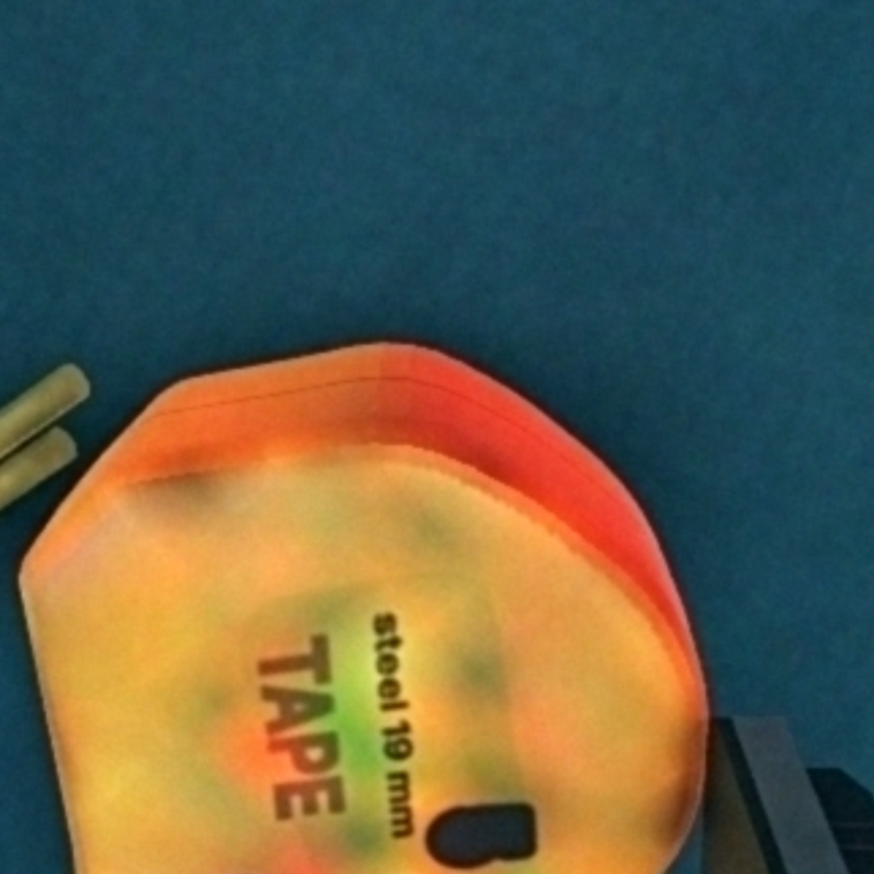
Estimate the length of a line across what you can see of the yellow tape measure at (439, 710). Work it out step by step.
Physical size ≈ 6.4 cm
Edge pixels: (54, 753), (702, 681)
Size in the image = sqrt((702 - 54)^2 + (753 - 681)^2) = 652 px
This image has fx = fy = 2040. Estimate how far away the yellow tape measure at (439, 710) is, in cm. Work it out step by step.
Depth = focal length * physical size / size in the image = 2040 * 6.4 / 652 = 20.0 cm
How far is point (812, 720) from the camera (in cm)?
23.8
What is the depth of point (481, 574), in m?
0.193
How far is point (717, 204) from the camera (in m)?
0.222
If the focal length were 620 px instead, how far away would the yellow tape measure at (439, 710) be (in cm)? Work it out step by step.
Depth = focal length * physical size / size in the image = 620 * 6.4 / 652 = 6.1 cm
